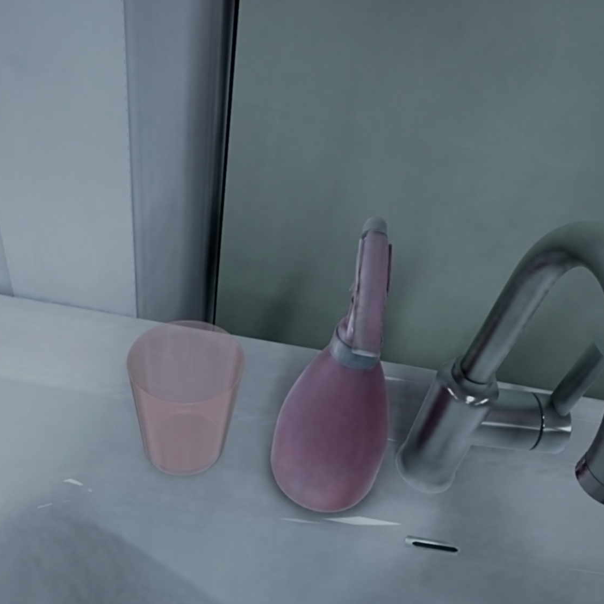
> What's the depth of the pink cup near 202,381 in this frame? Tell me briefly.
The depth is 44.9 centimeters.
> What's the depth of pixel 255,457 in this frame? Tell me briefly.
The depth is 44.8 centimeters.
> What's the depth of the pink spray bottle near 346,434 in this frame? Tell me briefly.
The depth is 36.8 centimeters.
